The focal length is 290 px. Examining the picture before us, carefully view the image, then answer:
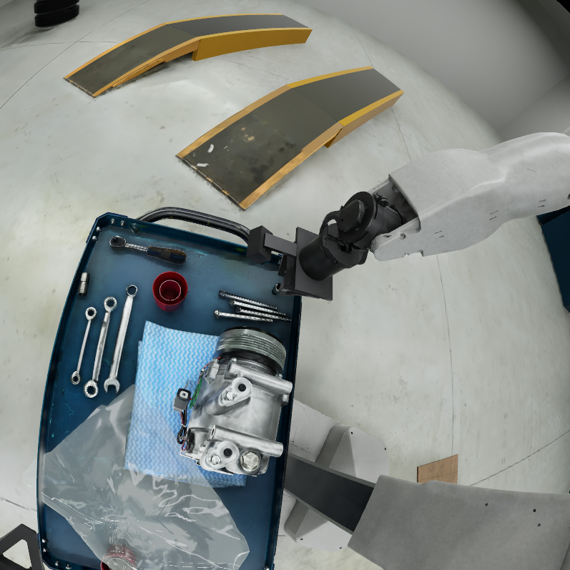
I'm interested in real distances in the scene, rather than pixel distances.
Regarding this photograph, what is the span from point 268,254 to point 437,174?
230 mm

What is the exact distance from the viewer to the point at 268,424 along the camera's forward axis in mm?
314

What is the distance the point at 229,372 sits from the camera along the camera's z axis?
1.019ft

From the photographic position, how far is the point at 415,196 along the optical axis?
0.903 feet

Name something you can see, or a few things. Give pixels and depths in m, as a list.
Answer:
- dark handled ratchet (177, 257): 0.460 m
- silver combination wrench (120, 342): 0.392 m
- silver metal compressor (248, 353): 0.368 m
- clear plastic bag (172, 543): 0.282 m

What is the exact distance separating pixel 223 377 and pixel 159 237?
29.5 cm

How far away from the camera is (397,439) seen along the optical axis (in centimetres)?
138.5

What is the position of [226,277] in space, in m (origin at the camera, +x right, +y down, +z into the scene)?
(-0.104, -0.015, 0.508)

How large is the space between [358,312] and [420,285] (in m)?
0.65

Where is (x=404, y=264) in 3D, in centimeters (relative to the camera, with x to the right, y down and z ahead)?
(83.4, -15.2, 190.4)

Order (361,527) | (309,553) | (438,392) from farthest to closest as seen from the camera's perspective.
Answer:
(438,392) → (309,553) → (361,527)

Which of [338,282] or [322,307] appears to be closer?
[322,307]

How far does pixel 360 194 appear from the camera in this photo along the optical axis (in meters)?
0.31

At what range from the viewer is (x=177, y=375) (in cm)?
40.9

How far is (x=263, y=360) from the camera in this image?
37.0 cm

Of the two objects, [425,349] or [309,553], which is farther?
[425,349]

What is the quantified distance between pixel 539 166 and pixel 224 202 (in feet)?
4.80

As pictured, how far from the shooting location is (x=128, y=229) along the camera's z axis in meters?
0.47
